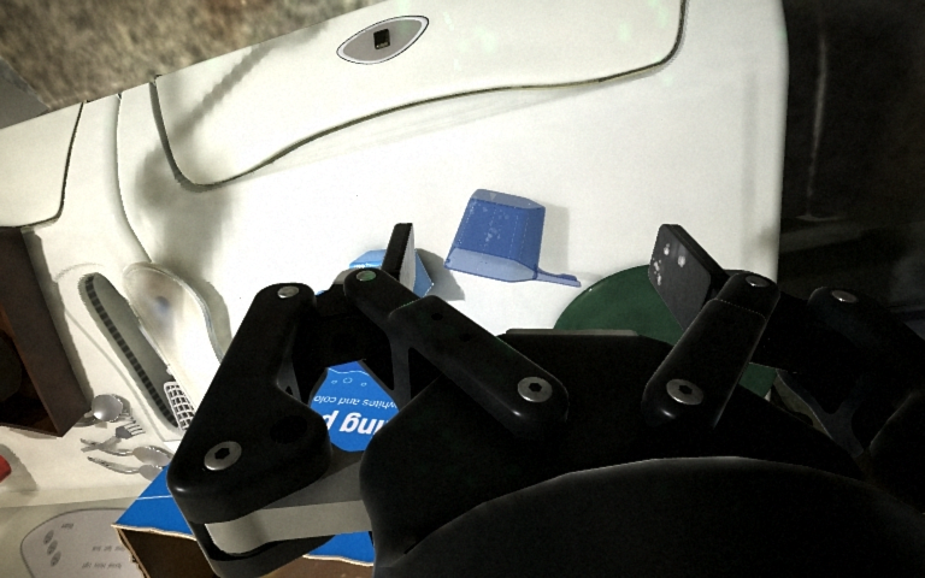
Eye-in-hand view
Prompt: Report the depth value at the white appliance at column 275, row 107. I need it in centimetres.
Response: approx. 46.8 centimetres

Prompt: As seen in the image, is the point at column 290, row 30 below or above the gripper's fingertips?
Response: above

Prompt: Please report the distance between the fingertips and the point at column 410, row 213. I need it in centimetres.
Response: approx. 30.5 centimetres

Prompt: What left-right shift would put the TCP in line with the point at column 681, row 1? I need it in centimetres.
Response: right 15.2 centimetres

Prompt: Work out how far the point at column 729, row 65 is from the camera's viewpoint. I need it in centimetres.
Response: approx. 36.3 centimetres

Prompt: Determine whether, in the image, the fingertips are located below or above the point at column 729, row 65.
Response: below

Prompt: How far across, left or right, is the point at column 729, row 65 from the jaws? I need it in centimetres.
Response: right 18.7 centimetres

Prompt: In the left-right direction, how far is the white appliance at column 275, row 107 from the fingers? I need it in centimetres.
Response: left 22.3 centimetres

